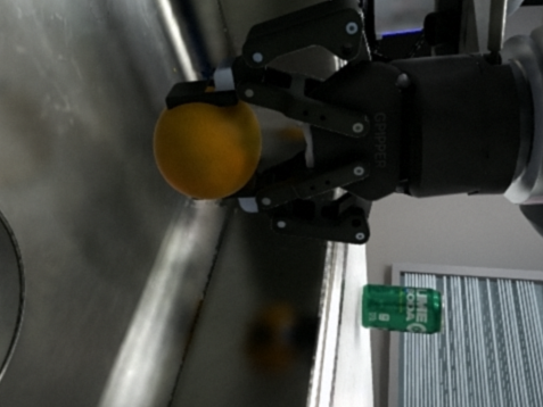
Q: does the green can at (384, 314) sit closer to the lens than the orange ball at (208, 142) does
Answer yes or no.
A: No
Q: does the surface at (87, 392) sit closer to the lens than the surface at (17, 272) does
Answer yes or no.
A: No
Q: does the surface at (397, 124) sit closer to the lens than the surface at (175, 356) does
Answer yes or no.
A: Yes
